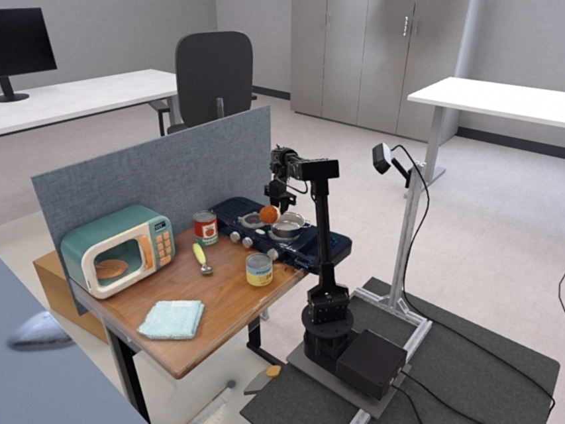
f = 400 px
For this image, determine the depth of the spot at <483, 275>. No need to be exact. Spell it out.
two hundred nine centimetres
Distance from camera to the teal toy microwave at <132, 243>: does it exceed 70 centimetres? (yes/no)
yes
Is the blue cloth at <171, 313> farther from the camera than the pot at <285, 226>, or is it the other way around?
the pot
Estimate the real-world distance between the teal toy microwave at <132, 243> and the spot at <221, 231>. No need to be exact. Spell it out.
thirty centimetres
Check whether the spot at <436, 207> lies at a greater depth than the tomato sauce can at <208, 225>. (yes/no)
yes
Estimate the camera's range to the spot at <388, 368>. No need to be exact. Spell it out.
seventy centimetres
